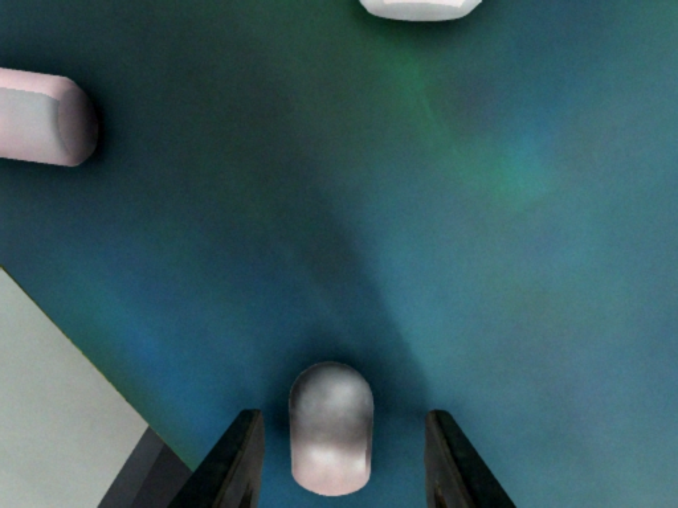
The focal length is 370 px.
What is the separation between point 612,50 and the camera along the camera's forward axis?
72 mm

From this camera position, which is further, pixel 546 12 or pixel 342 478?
pixel 342 478

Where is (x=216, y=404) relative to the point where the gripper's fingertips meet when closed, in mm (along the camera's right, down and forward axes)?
(-34, -3, 5)

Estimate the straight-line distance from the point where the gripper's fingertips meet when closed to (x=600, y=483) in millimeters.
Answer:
80

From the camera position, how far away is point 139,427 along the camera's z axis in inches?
42.58

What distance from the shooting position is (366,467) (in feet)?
0.307

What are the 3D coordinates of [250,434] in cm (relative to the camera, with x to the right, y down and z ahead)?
(-2.0, 4.0, 8.3)

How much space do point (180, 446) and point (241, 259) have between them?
0.061 meters

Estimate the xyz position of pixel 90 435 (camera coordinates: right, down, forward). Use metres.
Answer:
(-0.724, 0.531, 1.093)

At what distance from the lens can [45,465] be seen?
1132 mm

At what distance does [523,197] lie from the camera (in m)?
0.082

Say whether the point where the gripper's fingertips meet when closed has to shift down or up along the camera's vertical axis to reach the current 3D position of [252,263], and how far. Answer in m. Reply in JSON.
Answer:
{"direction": "up", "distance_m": 0.042}

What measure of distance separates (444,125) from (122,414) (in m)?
1.272

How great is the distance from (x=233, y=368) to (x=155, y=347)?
2.0 cm

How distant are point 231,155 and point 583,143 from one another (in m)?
0.074

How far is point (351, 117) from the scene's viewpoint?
77 millimetres

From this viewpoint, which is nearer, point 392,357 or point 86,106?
point 86,106

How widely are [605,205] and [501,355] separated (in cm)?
4.3

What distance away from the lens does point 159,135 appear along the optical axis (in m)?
0.078

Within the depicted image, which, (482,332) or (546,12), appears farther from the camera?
(482,332)

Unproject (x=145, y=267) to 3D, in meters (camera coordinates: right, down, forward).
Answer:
(-0.046, 0.003, 0.088)

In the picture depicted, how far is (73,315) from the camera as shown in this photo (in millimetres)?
93

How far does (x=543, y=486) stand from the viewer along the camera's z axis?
111 mm

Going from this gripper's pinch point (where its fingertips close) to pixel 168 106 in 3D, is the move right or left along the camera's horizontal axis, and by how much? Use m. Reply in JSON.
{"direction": "left", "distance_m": 0.036}
